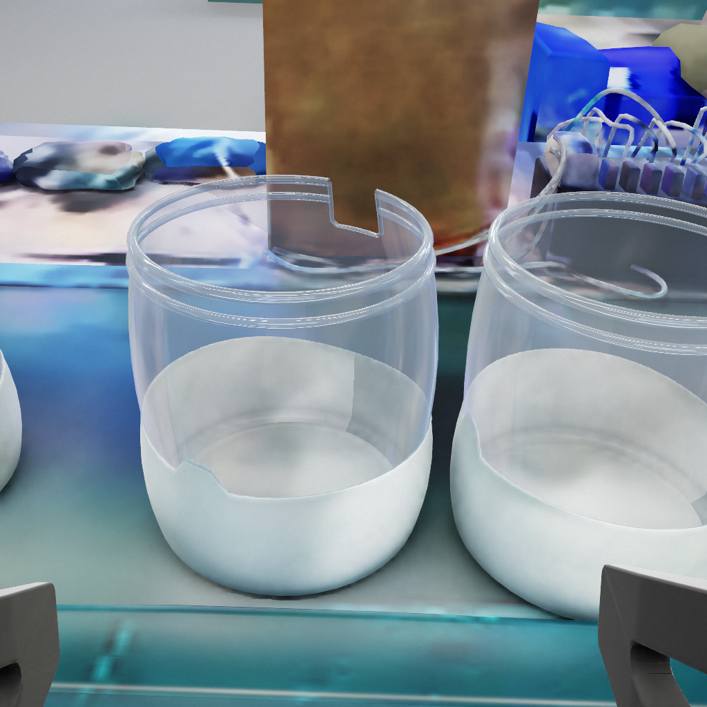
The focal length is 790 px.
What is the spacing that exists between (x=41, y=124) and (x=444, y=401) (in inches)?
32.53

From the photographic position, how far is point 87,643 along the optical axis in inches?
14.97

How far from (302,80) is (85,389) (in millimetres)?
327

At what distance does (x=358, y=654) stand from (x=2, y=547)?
21.3cm

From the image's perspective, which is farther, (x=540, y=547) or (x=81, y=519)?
(x=81, y=519)

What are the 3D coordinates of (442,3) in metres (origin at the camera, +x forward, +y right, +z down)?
(0.665, 0.075, -0.295)

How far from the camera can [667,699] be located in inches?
4.39

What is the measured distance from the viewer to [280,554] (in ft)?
1.287

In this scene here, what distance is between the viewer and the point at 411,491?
1.364 feet

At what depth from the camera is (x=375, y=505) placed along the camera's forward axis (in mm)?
396

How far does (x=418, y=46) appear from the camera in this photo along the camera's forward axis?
68.3cm

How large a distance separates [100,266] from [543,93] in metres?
1.195

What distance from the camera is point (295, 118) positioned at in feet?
2.328

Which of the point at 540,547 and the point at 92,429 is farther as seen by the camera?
the point at 92,429

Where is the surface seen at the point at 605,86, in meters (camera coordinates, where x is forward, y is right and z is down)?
(1.596, 0.508, -0.539)

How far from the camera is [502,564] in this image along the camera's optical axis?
41.5 centimetres

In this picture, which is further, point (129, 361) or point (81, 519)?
point (129, 361)
